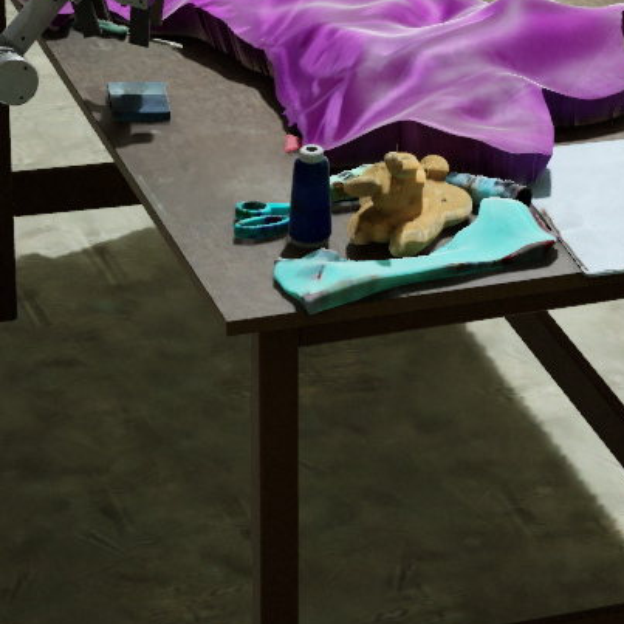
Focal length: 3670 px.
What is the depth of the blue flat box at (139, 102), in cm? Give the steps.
Real size ≈ 7.6 cm
Edge pixels: (110, 102), (168, 102)
Size in the image = 168 - 110 = 58 px
Depth = focal length · real size / size in the image = 3670 · 7.6 / 58 = 480.9 cm
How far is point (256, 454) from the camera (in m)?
4.457
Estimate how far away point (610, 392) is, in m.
5.279
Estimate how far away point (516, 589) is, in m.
5.275
